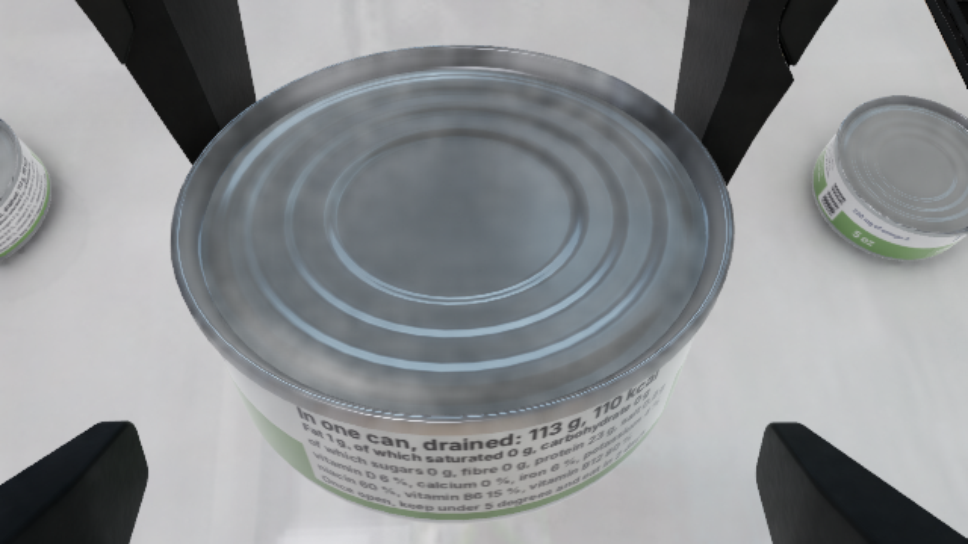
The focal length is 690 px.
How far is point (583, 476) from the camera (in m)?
0.101
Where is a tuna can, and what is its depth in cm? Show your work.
Position in the image: (398, 228)
Edges: (241, 398), (697, 136)
Size in the image = √((697 − 241)² + (398 − 136)²) = 526 px
Physical size ≈ 8.4 cm
Distance = focal length × physical size / size in the image = 690 × 8.4 / 526 = 11.0 cm
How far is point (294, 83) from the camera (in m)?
0.127
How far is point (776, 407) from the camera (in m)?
0.333
